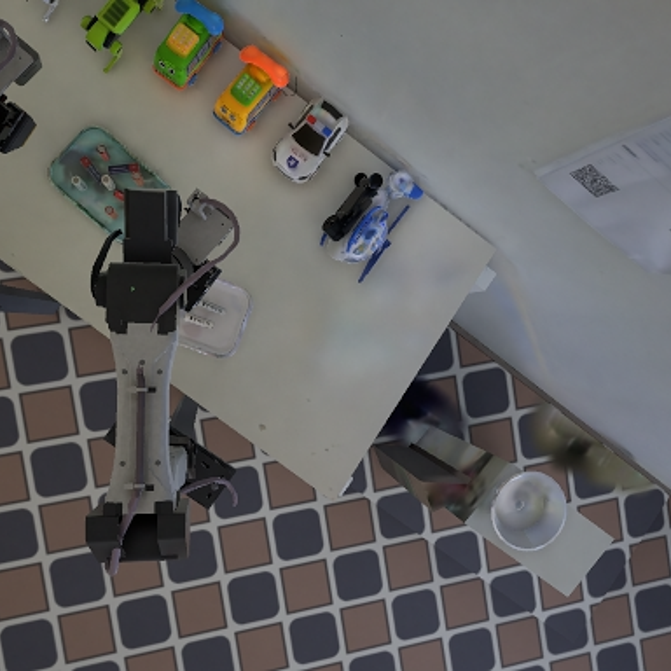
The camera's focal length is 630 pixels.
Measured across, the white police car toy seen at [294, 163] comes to 8.2 cm.
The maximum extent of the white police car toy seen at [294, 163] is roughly 13.7 cm.
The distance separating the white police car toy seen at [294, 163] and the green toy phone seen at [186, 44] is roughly 24.3 cm.
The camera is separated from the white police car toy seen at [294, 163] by 102.3 cm.
